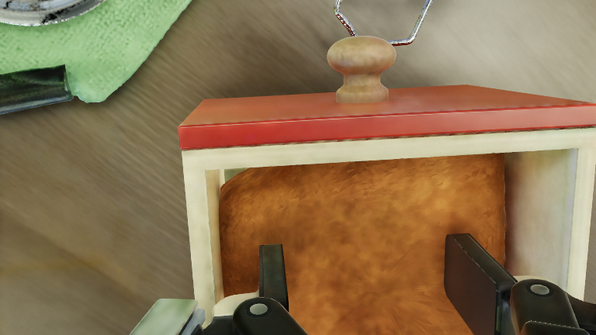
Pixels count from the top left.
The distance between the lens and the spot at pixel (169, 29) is 21.9cm.
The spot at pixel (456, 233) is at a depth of 16.6cm.
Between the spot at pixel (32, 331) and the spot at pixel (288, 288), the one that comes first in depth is the spot at pixel (288, 288).
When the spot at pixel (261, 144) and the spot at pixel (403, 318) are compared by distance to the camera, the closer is the spot at pixel (261, 144).
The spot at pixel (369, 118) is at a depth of 13.7cm.
